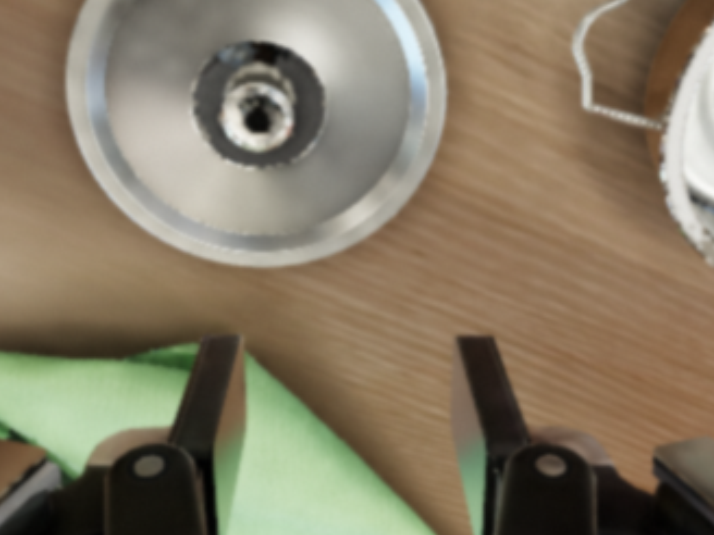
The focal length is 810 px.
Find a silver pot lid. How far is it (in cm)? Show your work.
Position in the image: (297, 64)
Edges: (65, 85), (446, 85)
Apparent span = 446 − 65 = 381 px
Actual span ≈ 9.8 cm
Depth = focal length × actual span / apparent span = 810 × 9.8 / 381 = 20.8 cm
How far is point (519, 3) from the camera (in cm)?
20.6
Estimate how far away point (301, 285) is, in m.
0.244
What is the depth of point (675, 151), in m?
0.193
